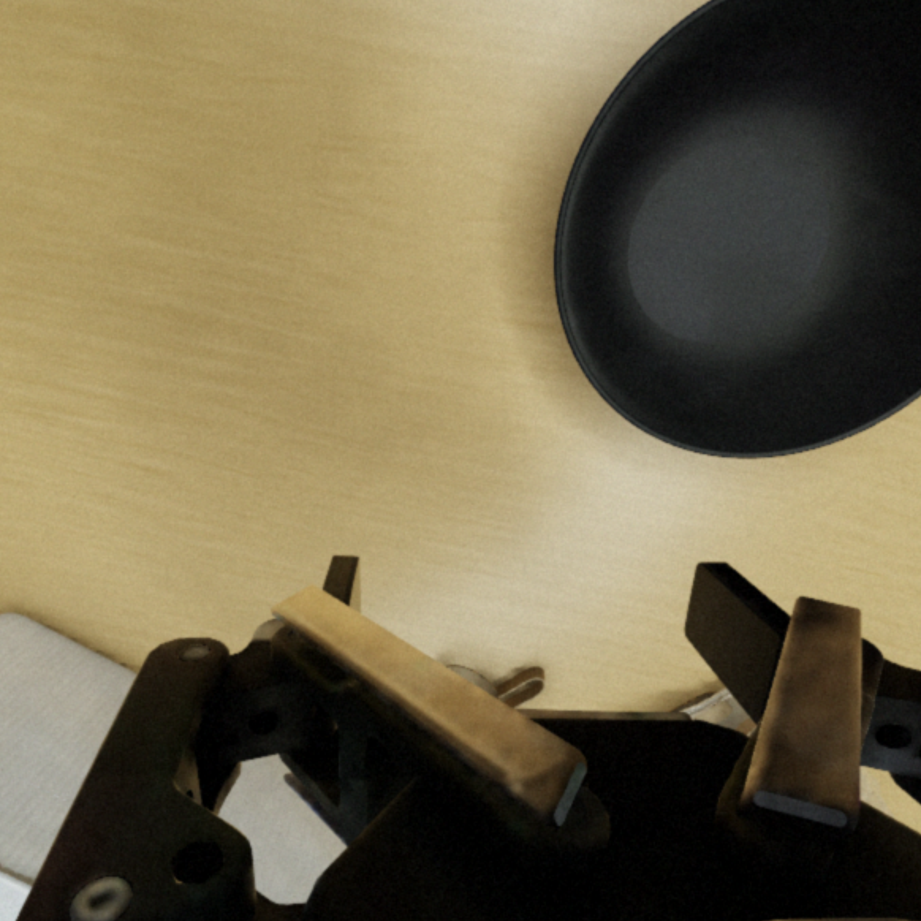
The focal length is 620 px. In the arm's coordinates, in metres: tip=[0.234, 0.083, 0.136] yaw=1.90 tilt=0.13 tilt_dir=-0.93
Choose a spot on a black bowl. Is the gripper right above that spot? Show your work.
Black bowl: pixel (788, 203)
Going straight down, the gripper lands at: (506, 415)
Error right in the image ≈ 0.119 m
Error up in the image ≈ 0.103 m
Image right, in the arm's axes = (cos(yaw), sin(yaw)) = (cos(1.90), sin(1.90)) = (-0.323, 0.946)
Image up, in the arm's axes = (-sin(yaw), cos(yaw)) = (-0.946, -0.323)
Move = error right * image right + error up * image up = 0.119 * (-0.323, 0.946) + 0.103 * (-0.946, -0.323) = (-0.136, 0.079) m
New position = tip + move = (0.234, 0.083) + (-0.136, 0.079) = (0.098, 0.162) m
Distance to move = sqrt((-0.136)^2 + 0.079^2) = 0.157 m
Lined up (within 0.02 m)? 0.157 >= 0.02, so no
